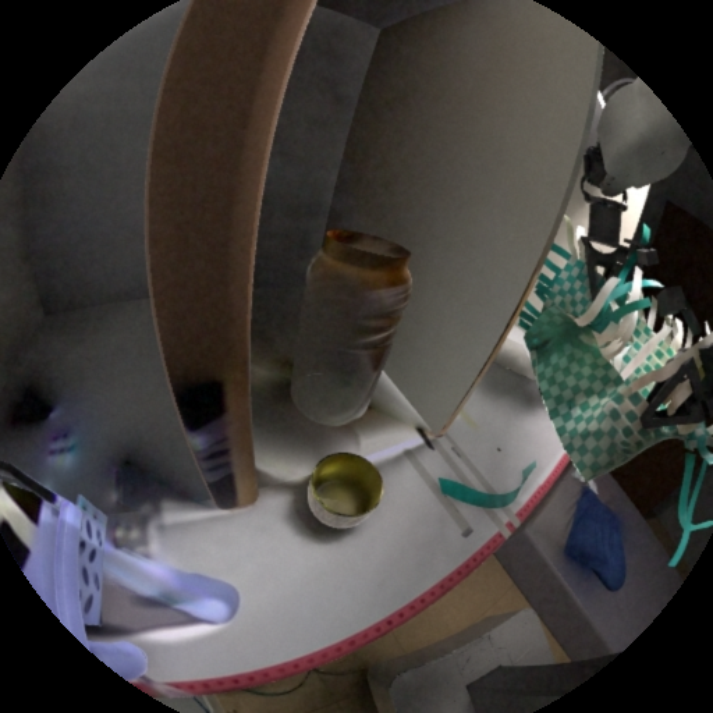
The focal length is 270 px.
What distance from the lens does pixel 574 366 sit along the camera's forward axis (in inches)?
10.64

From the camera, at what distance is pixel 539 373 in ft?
1.073

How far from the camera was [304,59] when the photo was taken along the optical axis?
22.6 cm

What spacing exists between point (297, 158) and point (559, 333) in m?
0.458

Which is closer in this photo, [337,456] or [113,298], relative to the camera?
[337,456]

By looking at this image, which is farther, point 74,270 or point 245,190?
point 74,270

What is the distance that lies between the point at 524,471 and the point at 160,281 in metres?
0.355

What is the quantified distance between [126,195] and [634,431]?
0.698 m

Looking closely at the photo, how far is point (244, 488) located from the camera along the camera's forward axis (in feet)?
0.503

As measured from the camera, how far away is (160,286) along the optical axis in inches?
2.53

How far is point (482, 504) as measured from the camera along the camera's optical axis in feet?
0.711

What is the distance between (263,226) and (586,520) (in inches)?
57.64

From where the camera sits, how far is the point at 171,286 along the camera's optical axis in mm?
66

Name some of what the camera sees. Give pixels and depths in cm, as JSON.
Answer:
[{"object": "cup", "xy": [344, 496], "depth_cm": 20.3}, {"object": "blue cloth", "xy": [599, 539], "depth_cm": 61.8}, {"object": "brown board", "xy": [217, 206], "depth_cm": 5.9}, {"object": "translucent jar", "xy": [359, 287], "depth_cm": 17.6}]

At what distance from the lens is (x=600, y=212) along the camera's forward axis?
0.247 metres

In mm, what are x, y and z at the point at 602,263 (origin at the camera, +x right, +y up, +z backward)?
(376, 142, -282)

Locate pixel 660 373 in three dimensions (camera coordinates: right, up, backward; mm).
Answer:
(302, -17, -150)

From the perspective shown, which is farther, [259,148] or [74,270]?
[74,270]
